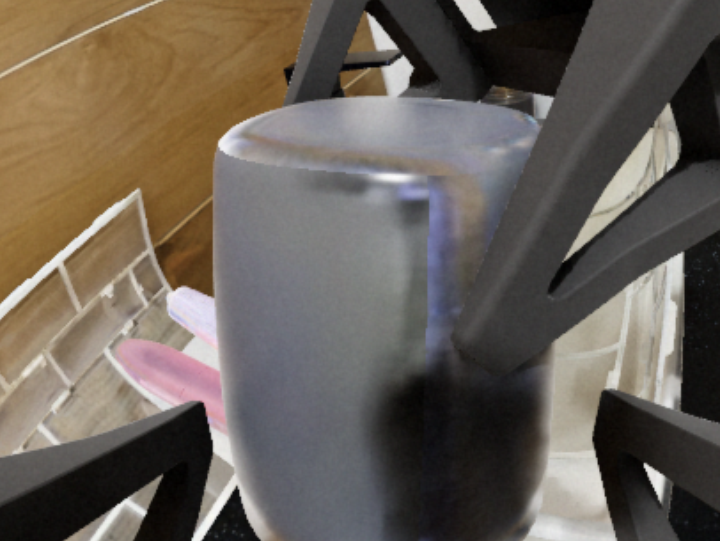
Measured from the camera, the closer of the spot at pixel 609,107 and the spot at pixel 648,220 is the spot at pixel 609,107.
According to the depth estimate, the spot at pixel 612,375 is 34.3 cm from the camera.
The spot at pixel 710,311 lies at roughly 43.3 cm from the camera.
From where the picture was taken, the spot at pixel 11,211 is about 35.0 cm away.
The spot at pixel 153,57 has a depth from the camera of 44.4 cm.
